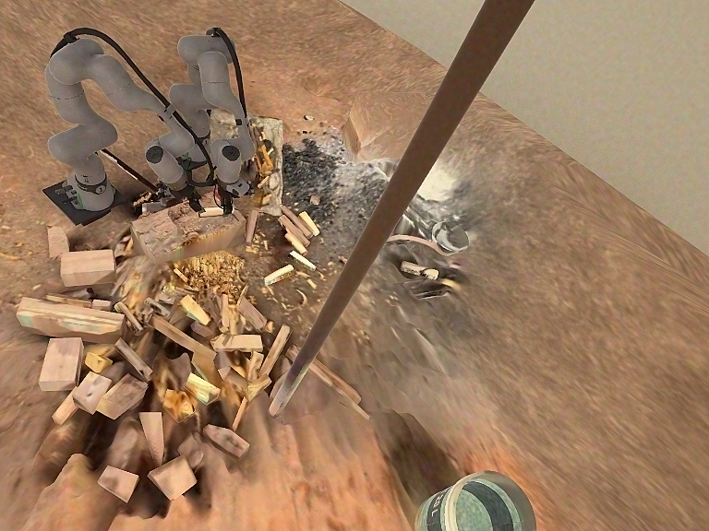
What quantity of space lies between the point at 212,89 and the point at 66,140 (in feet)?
1.865

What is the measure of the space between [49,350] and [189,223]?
2.424 ft

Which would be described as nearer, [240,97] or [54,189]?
[240,97]

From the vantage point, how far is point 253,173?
262.9cm

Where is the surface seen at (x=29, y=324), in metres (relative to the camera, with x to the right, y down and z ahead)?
(-1.205, 0.217, 1.862)

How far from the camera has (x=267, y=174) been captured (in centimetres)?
266.6

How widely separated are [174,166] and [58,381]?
0.856 metres

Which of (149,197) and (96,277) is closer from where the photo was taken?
(96,277)

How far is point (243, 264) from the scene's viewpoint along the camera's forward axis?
92.76 inches

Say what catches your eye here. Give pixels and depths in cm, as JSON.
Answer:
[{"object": "brown wood block", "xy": [90, 263], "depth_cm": 204.3}, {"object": "big wooden chopping block", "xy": [183, 241], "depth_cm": 215.0}, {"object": "light brown wood offcut", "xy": [56, 238], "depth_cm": 214.7}]

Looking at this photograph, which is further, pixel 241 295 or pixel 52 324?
pixel 241 295

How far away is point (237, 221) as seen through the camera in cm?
229.0

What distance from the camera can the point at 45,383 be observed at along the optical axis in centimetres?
173.2

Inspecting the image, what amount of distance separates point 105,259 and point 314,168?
1.153 metres

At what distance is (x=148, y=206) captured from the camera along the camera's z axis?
2.287 metres

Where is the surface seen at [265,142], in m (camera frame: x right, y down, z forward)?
(-0.489, -0.677, 2.762)

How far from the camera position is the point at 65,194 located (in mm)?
2180

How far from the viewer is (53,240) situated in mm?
2136
